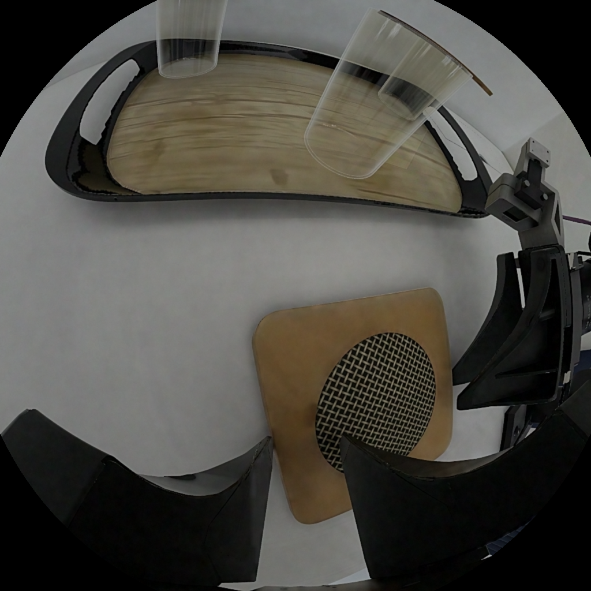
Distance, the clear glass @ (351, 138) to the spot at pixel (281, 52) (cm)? Looks like 24.4 cm.
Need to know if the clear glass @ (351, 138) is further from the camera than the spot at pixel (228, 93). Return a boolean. false
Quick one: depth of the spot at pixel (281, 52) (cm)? The depth is 17.5 cm.
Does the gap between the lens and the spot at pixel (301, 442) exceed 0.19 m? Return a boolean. false
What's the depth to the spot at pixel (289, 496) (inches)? The spot at pixel (289, 496) sits about 3.8 in away.
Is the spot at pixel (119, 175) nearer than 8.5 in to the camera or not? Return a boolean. true
